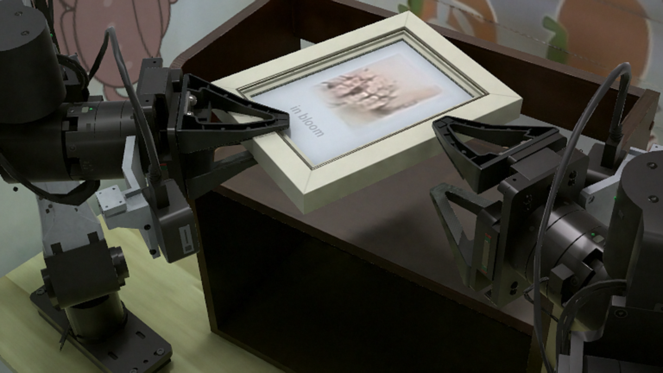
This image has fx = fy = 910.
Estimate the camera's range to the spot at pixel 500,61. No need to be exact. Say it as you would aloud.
Eighty-five centimetres.
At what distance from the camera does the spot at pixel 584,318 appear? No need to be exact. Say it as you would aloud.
Fifty-two centimetres.
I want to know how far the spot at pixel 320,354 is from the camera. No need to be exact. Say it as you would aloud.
One hundred five centimetres.
